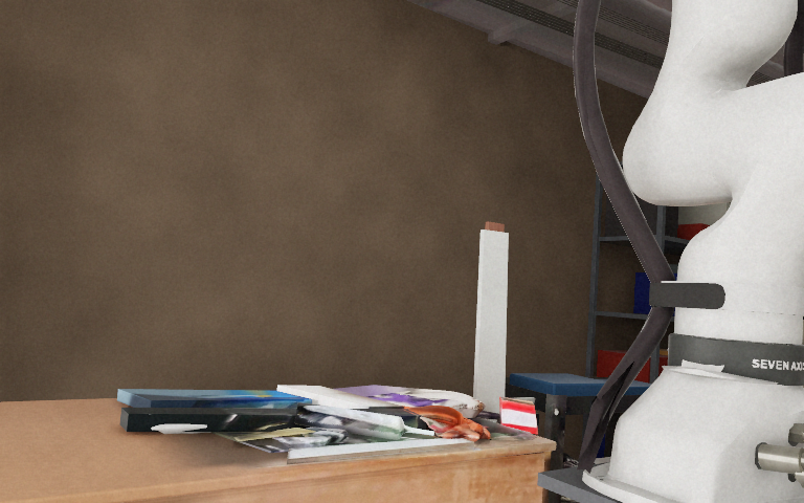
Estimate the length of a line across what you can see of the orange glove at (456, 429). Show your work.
Actual size ≈ 12.3 cm
Edges: (429, 426), (489, 433)
Apparent size = √((489 - 429)² + (433 - 426)²) = 60 px
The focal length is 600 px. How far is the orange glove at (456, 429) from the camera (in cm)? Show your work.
Distance from the camera = focal length × actual size / apparent size = 600 × 12.3 / 60 = 123.0 cm
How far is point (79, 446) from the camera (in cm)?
97.1
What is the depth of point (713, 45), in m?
0.580
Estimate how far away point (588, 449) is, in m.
0.547
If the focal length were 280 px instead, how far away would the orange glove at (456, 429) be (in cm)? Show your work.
Distance from the camera = focal length × actual size / apparent size = 280 × 12.3 / 60 = 57.4 cm
